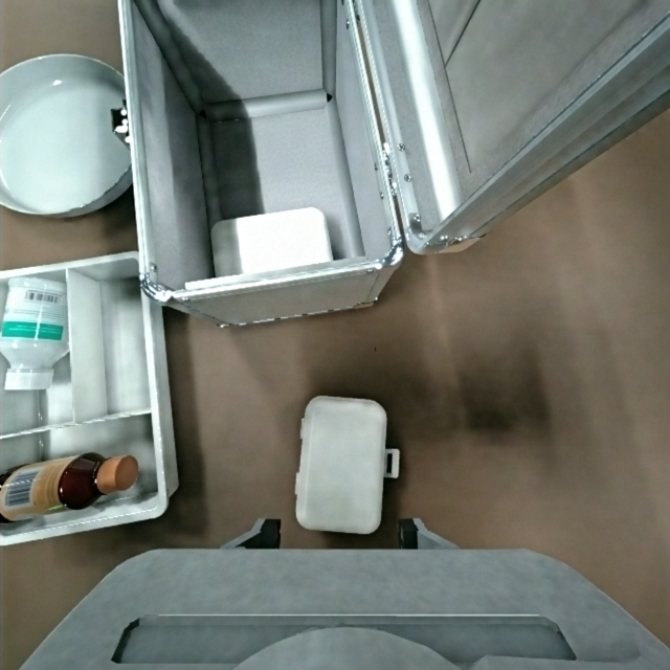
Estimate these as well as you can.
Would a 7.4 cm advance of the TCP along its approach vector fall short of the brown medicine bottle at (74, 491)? nope
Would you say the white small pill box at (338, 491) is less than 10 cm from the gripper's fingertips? yep
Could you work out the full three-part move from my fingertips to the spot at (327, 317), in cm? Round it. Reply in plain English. Approximately 1 cm to the left, 16 cm up and 8 cm forward.
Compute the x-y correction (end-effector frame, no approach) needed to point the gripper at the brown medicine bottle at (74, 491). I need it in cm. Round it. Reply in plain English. Roughly 21 cm to the left and 1 cm up.
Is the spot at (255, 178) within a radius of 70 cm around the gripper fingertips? yep
